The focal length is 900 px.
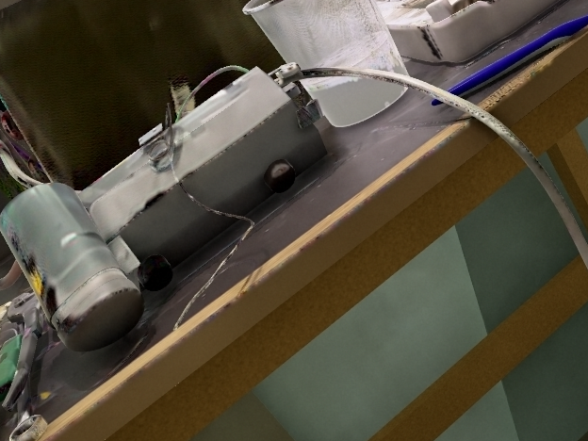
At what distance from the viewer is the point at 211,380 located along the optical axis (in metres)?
0.66

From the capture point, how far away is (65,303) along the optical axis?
62.1cm

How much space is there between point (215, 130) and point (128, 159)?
68 mm

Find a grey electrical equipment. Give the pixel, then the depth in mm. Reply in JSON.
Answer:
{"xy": [58, 248], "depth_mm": 638}

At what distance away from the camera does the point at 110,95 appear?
80.2cm

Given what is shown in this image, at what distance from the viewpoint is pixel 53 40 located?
785 mm

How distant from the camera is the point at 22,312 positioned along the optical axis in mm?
765

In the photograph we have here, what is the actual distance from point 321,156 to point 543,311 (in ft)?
2.31

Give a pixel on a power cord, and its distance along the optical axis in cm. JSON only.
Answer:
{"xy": [323, 72], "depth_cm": 73.9}

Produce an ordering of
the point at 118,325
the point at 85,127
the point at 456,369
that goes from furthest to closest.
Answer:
the point at 456,369, the point at 85,127, the point at 118,325

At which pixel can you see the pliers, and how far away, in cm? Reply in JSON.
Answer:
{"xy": [23, 312], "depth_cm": 76.4}

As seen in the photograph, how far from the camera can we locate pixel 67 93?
0.79 m

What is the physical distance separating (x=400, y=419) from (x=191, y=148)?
2.326 feet

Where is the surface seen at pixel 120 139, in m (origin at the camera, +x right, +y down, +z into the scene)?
(-0.150, -0.071, 0.807)

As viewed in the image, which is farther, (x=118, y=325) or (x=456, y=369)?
(x=456, y=369)

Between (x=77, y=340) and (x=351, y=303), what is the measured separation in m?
0.20

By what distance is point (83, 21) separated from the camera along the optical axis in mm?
791

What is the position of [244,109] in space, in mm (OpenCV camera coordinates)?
(-38, -86, 702)

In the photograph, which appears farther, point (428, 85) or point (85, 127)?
point (85, 127)

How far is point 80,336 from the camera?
0.62m
